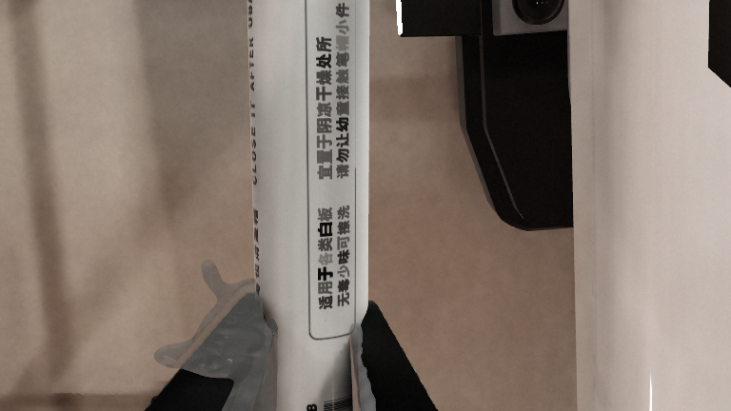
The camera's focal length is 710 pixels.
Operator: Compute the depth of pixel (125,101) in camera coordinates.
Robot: 92.5cm
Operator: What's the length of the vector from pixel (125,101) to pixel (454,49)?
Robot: 43.1cm
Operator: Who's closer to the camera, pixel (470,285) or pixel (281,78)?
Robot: pixel (281,78)
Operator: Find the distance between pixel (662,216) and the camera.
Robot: 22.1cm
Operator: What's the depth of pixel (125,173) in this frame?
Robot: 94.5cm
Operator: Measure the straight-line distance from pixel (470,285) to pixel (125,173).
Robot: 48.9cm
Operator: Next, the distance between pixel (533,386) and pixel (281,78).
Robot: 99.8cm
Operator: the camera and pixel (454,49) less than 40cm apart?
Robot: nope
